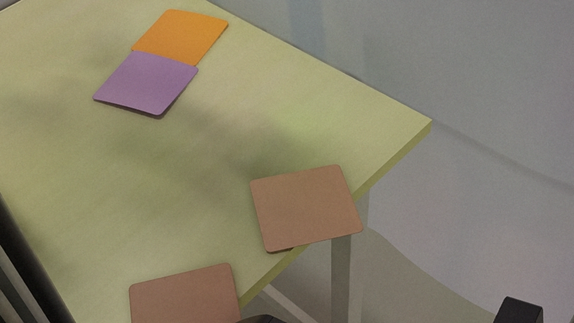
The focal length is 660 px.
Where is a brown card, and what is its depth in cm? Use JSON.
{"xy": [311, 193], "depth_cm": 68.8}
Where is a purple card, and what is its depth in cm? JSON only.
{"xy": [156, 86], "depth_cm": 81.2}
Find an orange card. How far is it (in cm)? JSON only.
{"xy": [194, 28], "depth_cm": 88.8}
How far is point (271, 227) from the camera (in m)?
0.662
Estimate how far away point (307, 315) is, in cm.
122.5
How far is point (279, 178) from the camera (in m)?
0.706
